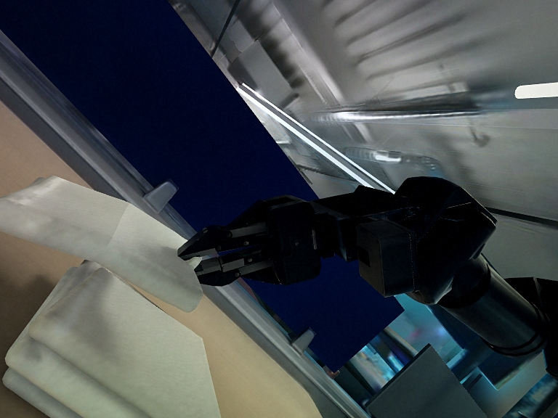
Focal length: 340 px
<question>Check whether the surface at (x=130, y=405) lies at a greater depth than the surface at (x=162, y=138). True or false?</question>
<answer>False</answer>
<question>Quick one: the folded white towel at (x=91, y=228) or the surface at (x=329, y=265), which is farther out from the camera? Tell me briefly.</question>
<answer>The surface at (x=329, y=265), it's more distant.</answer>
<question>What's the z-distance of the surface at (x=468, y=229) from the camera? Tell me briefly.</question>
<answer>Maybe 0.381 m.</answer>
<question>What's the as-the-crow-flies distance from the folded white towel at (x=91, y=228) to the surface at (x=498, y=358)? Tell me briefly.</question>
<answer>Around 1.996 m.</answer>
<question>How far away from the viewer does the surface at (x=498, y=358) sit? Tell me briefly.</question>
<answer>Roughly 1.683 m from the viewpoint.</answer>
<question>Quick check: how far is the surface at (x=130, y=405) from the surface at (x=17, y=29)? Tell me briefly.</question>
<answer>Around 0.754 m.</answer>
<question>Which of the two, the surface at (x=9, y=236) or the surface at (x=17, y=29), is further from the camera? Tell me briefly.</question>
<answer>The surface at (x=17, y=29) lies farther out.</answer>
<question>Please compute the straight-line distance between the surface at (x=9, y=236) and the surface at (x=162, y=138). Tell me briefly.</question>
<answer>About 0.463 m, straight-line.</answer>
